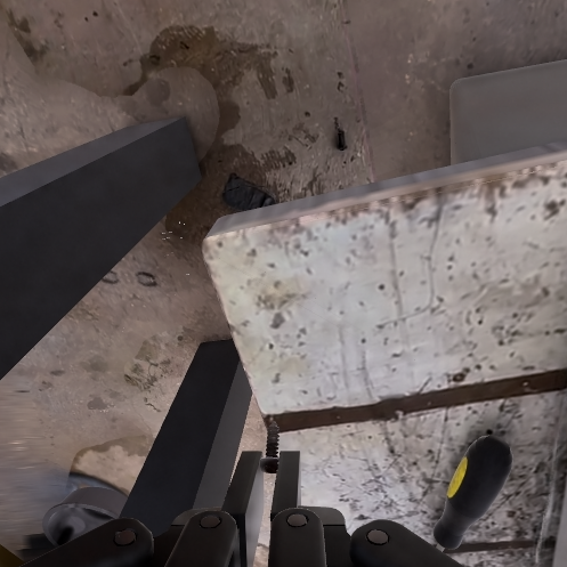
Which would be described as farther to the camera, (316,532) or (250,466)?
(250,466)

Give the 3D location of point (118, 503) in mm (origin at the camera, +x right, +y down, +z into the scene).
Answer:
(-587, 785, 1631)

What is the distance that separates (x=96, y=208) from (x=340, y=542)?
584mm

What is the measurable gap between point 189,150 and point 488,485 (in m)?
0.877

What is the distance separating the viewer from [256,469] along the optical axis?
0.137 m

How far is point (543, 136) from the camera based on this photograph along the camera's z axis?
0.403m

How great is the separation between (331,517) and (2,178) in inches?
25.91

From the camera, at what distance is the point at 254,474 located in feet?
0.441

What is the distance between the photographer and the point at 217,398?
1.029 m

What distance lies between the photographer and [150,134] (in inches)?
31.40

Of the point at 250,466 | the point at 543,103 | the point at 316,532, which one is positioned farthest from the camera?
the point at 543,103

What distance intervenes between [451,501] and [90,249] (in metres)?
0.490

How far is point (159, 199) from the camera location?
2.626 ft

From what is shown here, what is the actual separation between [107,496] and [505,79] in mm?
1713

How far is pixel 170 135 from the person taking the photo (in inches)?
34.90

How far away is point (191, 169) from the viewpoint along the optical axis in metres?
0.973

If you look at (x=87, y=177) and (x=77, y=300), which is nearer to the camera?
(x=77, y=300)

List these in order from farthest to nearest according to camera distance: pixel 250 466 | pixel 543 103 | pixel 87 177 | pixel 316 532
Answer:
pixel 87 177, pixel 543 103, pixel 250 466, pixel 316 532

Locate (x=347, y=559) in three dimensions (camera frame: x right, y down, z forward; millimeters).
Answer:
(14, 61, 100)

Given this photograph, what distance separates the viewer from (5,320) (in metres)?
0.435

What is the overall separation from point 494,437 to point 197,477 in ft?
2.245

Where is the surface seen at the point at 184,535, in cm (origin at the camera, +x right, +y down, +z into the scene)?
(-2.2, 5.6, 10.0)
